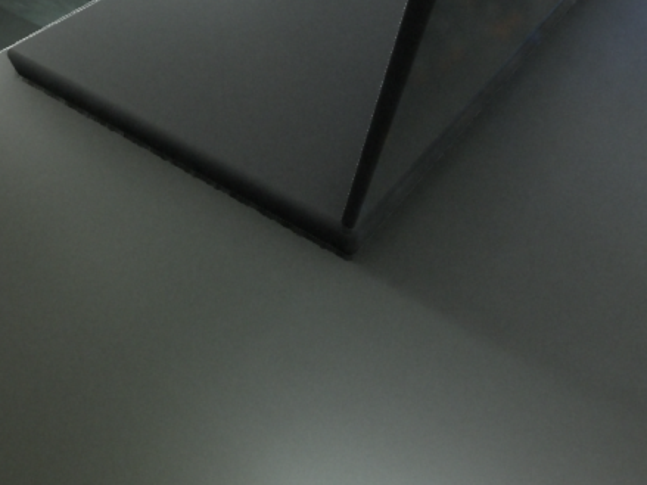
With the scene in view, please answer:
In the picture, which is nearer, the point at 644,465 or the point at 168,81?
the point at 644,465

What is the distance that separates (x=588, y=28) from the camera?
287mm

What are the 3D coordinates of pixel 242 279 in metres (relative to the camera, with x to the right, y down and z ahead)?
(-0.031, 0.014, 0.198)

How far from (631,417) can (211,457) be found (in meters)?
0.127

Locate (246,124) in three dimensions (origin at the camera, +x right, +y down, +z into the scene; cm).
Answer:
(-3.4, -5.2, 22.7)

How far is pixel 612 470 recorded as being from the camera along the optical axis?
14.6 cm

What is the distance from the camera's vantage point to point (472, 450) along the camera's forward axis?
153 millimetres

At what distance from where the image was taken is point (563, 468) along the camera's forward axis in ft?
0.485

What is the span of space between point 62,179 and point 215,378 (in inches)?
5.28

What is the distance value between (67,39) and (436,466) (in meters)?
0.287

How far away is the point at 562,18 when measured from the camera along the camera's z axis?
11.64 inches

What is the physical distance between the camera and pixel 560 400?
0.160 m

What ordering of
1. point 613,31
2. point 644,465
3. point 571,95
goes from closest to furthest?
point 644,465
point 571,95
point 613,31

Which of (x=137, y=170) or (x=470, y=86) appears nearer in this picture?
(x=470, y=86)

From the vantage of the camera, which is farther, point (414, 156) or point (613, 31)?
point (613, 31)

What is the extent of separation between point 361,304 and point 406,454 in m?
0.054

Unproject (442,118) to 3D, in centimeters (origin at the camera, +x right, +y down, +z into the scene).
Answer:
(4.6, -4.7, 19.6)

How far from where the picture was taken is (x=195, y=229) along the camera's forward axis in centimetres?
21.6

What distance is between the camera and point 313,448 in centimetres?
15.7

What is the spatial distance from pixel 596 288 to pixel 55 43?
0.970 feet

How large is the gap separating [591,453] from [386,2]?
0.794ft

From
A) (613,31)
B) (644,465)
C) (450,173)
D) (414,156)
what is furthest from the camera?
(613,31)

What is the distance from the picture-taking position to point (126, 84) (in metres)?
0.254
